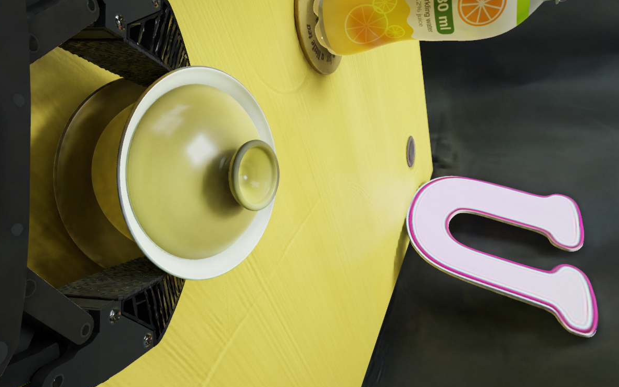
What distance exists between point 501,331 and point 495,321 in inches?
0.68

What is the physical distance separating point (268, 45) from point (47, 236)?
203 millimetres

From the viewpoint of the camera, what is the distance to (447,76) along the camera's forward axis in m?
0.906

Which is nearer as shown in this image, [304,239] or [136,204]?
[136,204]

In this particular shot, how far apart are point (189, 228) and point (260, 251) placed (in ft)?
0.493

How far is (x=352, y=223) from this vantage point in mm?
454

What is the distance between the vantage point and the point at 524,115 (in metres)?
0.793

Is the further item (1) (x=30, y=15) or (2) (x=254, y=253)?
(2) (x=254, y=253)

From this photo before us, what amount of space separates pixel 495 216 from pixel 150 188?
666mm

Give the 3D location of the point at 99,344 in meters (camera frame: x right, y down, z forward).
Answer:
(-0.063, 0.045, 0.113)

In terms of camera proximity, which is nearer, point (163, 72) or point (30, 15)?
point (30, 15)

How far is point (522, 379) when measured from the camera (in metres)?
0.504

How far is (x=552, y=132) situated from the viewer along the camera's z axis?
0.767 meters

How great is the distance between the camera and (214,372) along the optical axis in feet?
0.845

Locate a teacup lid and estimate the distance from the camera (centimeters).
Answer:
(175, 192), 14.2 centimeters

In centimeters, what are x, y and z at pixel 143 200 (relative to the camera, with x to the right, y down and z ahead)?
(-6.1, 0.3, 13.8)

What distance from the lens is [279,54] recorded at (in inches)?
11.98

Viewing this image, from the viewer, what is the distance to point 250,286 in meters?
0.287
